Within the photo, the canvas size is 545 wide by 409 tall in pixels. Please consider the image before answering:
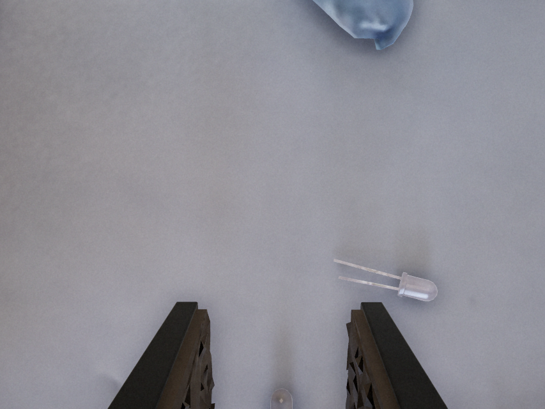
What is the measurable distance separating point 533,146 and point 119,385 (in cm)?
11.9

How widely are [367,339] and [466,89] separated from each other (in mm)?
79

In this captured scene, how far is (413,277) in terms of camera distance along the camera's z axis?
4.48 inches

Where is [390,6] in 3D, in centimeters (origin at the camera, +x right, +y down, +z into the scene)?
(2.9, -4.9, 12.0)

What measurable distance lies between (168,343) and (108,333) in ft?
0.155

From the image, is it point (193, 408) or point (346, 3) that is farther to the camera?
point (346, 3)

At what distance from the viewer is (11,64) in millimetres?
131

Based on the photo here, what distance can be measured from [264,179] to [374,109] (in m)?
0.034

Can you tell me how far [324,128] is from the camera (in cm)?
12.6

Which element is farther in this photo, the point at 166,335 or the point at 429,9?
the point at 429,9

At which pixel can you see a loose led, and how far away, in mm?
(425, 287), 112 mm

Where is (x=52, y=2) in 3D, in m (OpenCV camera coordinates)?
(-0.060, -0.055, 0.134)

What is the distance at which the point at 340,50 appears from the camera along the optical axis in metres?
0.130

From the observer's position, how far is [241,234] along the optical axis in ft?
0.398

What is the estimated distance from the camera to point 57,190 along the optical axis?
0.408 feet

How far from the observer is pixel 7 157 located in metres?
0.126

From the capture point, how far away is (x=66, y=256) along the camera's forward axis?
12.1 centimetres

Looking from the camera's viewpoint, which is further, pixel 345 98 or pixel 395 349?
pixel 345 98
